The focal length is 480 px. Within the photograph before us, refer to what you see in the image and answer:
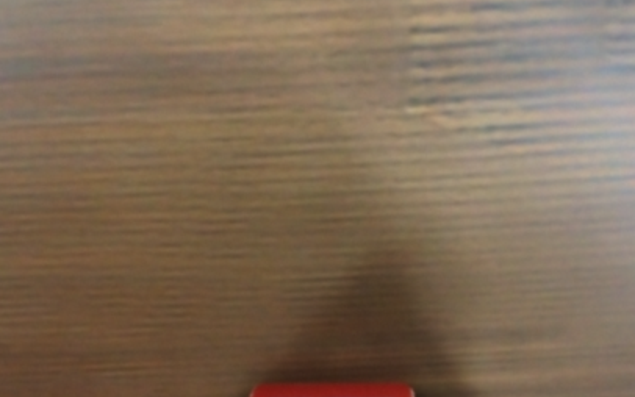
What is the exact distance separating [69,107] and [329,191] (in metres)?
0.041

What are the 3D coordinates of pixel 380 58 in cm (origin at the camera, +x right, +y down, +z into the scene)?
(1.0, -2.0, 7.1)

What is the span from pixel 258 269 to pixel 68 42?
0.043 metres

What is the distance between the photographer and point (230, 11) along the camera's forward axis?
2.82 inches

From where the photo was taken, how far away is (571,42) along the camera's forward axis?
68mm

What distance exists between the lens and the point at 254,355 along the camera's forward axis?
87mm

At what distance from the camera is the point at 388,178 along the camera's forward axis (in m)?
0.076

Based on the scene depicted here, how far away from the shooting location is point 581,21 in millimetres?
67

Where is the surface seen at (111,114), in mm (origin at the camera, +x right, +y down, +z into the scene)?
(-31, -12, 77)

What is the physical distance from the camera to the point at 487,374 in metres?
0.084

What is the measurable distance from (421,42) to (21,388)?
0.094 meters

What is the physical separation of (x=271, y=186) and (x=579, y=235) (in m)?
0.051

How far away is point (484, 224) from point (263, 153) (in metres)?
0.037

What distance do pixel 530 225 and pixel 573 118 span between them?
0.018 meters

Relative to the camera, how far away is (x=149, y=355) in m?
0.088

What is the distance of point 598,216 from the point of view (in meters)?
0.074

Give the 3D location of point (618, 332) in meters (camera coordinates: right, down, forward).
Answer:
(0.054, 0.024, 0.079)

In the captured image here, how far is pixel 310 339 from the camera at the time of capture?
0.085 m
